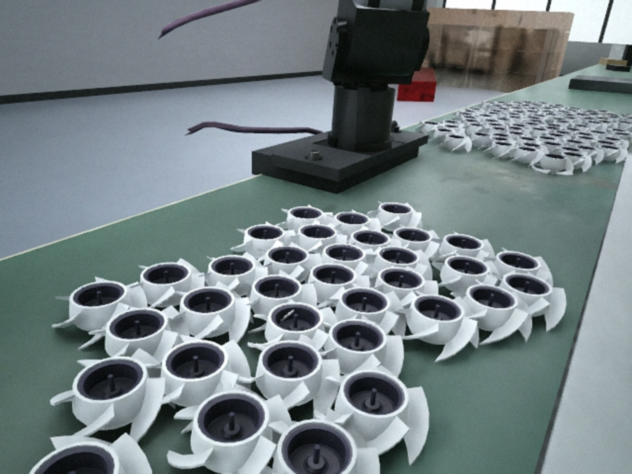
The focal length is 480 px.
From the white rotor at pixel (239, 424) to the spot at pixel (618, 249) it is 31.5 cm.
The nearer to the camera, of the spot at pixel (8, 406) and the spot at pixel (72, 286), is the spot at pixel (8, 406).
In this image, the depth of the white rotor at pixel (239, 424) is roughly 16.8 cm.
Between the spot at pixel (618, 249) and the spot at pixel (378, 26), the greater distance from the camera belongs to the spot at pixel (378, 26).
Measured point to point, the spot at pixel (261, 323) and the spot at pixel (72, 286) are 11.0 cm apart.
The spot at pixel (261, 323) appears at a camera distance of 24.0 cm.
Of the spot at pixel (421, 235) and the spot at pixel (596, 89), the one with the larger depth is the spot at pixel (596, 89).
